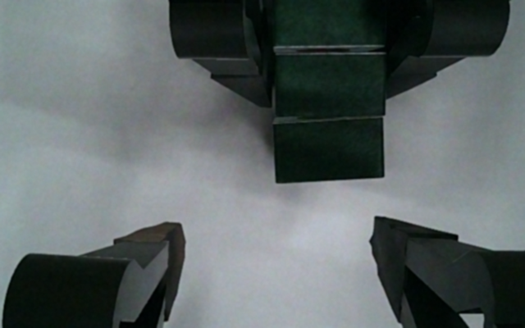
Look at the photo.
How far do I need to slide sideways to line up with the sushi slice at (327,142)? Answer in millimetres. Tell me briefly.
Looks like 17 millimetres to the right.
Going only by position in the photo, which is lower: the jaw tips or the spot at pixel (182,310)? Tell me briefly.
In the photo, the spot at pixel (182,310) appears lower than the jaw tips.
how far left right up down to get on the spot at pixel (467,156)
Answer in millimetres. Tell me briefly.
Jog 77 millimetres to the right and 10 millimetres up.
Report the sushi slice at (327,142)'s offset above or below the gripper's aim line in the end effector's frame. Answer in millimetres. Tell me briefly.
Move 26 millimetres up.
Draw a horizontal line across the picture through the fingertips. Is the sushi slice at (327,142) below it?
No.
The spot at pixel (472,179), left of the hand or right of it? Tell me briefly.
Right for the spot at pixel (472,179).
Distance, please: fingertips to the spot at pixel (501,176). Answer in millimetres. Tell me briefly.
Around 107 millimetres to the spot at pixel (501,176).
